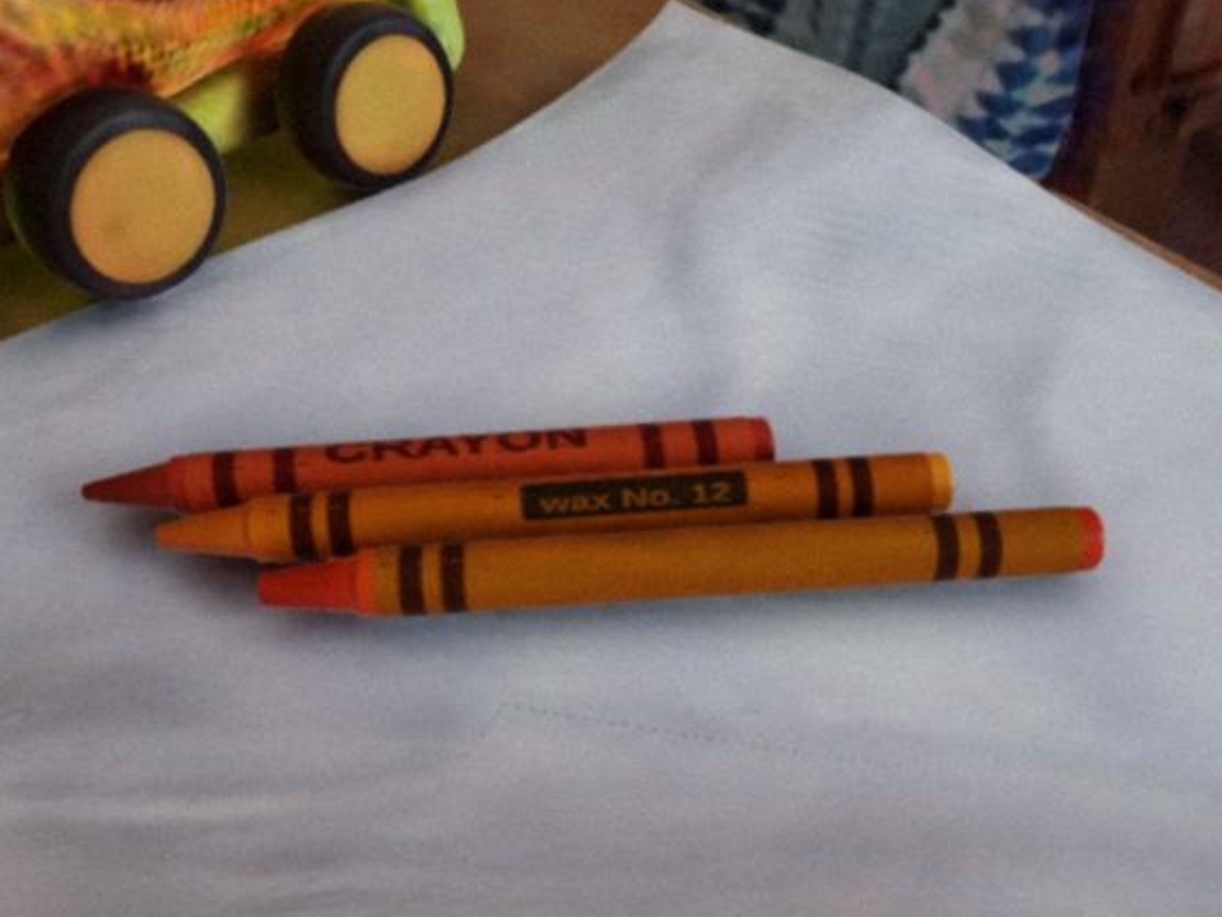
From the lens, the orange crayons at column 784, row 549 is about 138 mm away.
